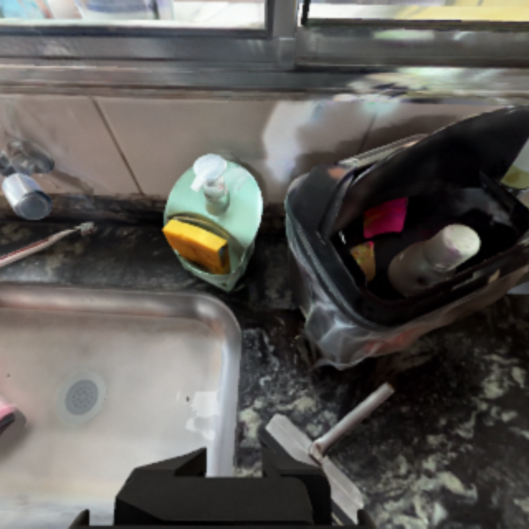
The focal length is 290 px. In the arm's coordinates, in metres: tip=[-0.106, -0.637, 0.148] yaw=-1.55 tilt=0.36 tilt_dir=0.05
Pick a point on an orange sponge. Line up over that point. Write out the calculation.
Orange sponge: at (192, 248)
Going straight down, the gripper lands at: (242, 431)
Gap right in the picture: about -0.061 m
Gap up in the picture: about 0.206 m
Picture right, in the arm's axes = (cos(yaw), sin(yaw)) = (cos(-1.55), sin(-1.55)) = (0.021, -1.000)
Picture up, in the arm's axes = (-sin(yaw), cos(yaw)) = (1.000, 0.021)
Move = gap right * picture right + gap up * picture up = -0.061 * (0.021, -1.000) + 0.206 * (1.000, 0.021) = (0.205, 0.065) m
New position = tip + move = (-0.106, -0.637) + (0.205, 0.065) = (0.099, -0.572) m
Distance to move = sqrt(0.205^2 + 0.065^2) = 0.215 m
Lined up to begin with (within 0.02 m)? 0.215 >= 0.02, so no
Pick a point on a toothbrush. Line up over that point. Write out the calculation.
Toothbrush: at (88, 228)
Going straight down, the gripper lands at: (242, 431)
Gap right in the picture: about -0.259 m
Gap up in the picture: about 0.297 m
Picture right, in the arm's axes = (cos(yaw), sin(yaw)) = (cos(-1.55), sin(-1.55)) = (0.021, -1.000)
Picture up, in the arm's axes = (-sin(yaw), cos(yaw)) = (1.000, 0.021)
Move = gap right * picture right + gap up * picture up = -0.259 * (0.021, -1.000) + 0.297 * (1.000, 0.021) = (0.292, 0.265) m
New position = tip + move = (-0.106, -0.637) + (0.292, 0.265) = (0.186, -0.372) m
Distance to move = sqrt(0.292^2 + 0.265^2) = 0.394 m
Lined up to begin with (within 0.02 m)? 0.394 >= 0.02, so no
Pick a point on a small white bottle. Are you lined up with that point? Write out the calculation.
Small white bottle: at (438, 257)
Going straight down, the gripper lands at: (242, 431)
Gap right in the picture: about 0.174 m
Gap up in the picture: about 0.145 m
Picture right, in the arm's axes = (cos(yaw), sin(yaw)) = (cos(-1.55), sin(-1.55)) = (0.021, -1.000)
Picture up, in the arm's axes = (-sin(yaw), cos(yaw)) = (1.000, 0.021)
Move = gap right * picture right + gap up * picture up = 0.174 * (0.021, -1.000) + 0.145 * (1.000, 0.021) = (0.149, -0.171) m
New position = tip + move = (-0.106, -0.637) + (0.149, -0.171) = (0.043, -0.808) m
Distance to move = sqrt(0.149^2 + (-0.171)^2) = 0.227 m
Lined up (within 0.02 m)? 0.227 >= 0.02, so no
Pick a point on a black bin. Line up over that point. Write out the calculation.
Black bin: at (467, 181)
Going straight down, the gripper lands at: (242, 431)
Gap right in the picture: about 0.214 m
Gap up in the picture: about 0.218 m
Picture right, in the arm's axes = (cos(yaw), sin(yaw)) = (cos(-1.55), sin(-1.55)) = (0.021, -1.000)
Picture up, in the arm's axes = (-sin(yaw), cos(yaw)) = (1.000, 0.021)
Move = gap right * picture right + gap up * picture up = 0.214 * (0.021, -1.000) + 0.218 * (1.000, 0.021) = (0.222, -0.209) m
New position = tip + move = (-0.106, -0.637) + (0.222, -0.209) = (0.116, -0.846) m
Distance to move = sqrt(0.222^2 + (-0.209)^2) = 0.305 m
Lined up to begin with (within 0.02 m)? 0.305 >= 0.02, so no
